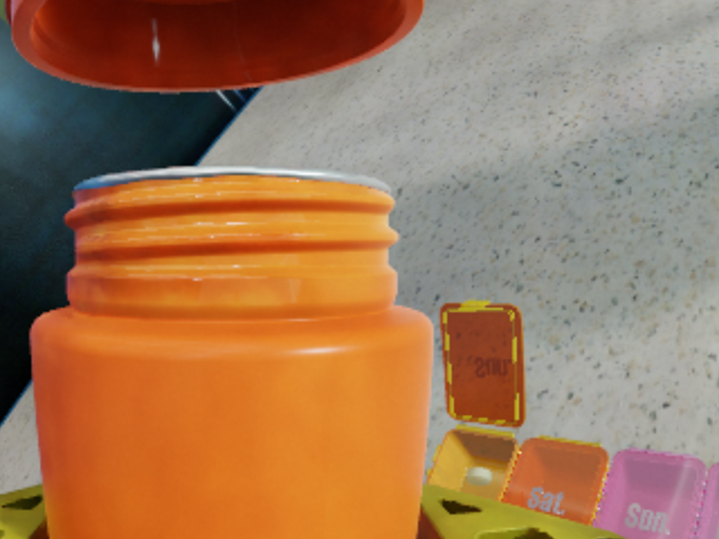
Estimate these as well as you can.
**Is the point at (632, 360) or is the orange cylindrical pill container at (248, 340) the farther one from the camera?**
the point at (632, 360)

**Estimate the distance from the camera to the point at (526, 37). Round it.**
0.38 meters

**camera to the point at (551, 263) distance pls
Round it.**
0.24 meters

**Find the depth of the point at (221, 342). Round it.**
0.05 meters

